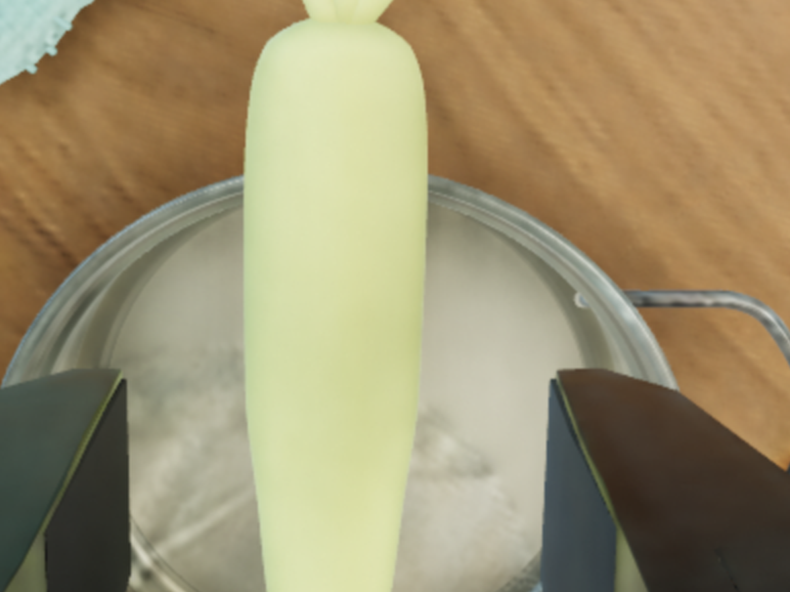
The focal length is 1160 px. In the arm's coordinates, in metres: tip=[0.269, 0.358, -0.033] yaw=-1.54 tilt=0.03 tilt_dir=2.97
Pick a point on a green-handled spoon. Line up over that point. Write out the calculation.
Green-handled spoon: pixel (303, 343)
Spot straight below the gripper: (344, 378)
Offset right in the image ≈ -0.005 m
Offset up in the image ≈ 0.005 m
Image right, in the arm's axes = (cos(yaw), sin(yaw)) = (cos(-1.54), sin(-1.54)) = (0.031, -1.000)
Image up, in the arm's axes = (-sin(yaw), cos(yaw)) = (1.000, 0.031)
Move = offset right * image right + offset up * image up = -0.005 * (0.031, -1.000) + 0.005 * (1.000, 0.031) = (0.005, 0.005) m
Goal = tip + move = (0.269, 0.358) + (0.005, 0.005) = (0.274, 0.363) m
Length of the move = sqrt(0.005^2 + 0.005^2) = 0.007 m
Lined up before the move (within 0.02 m)? 0.007 < 0.02, so yes
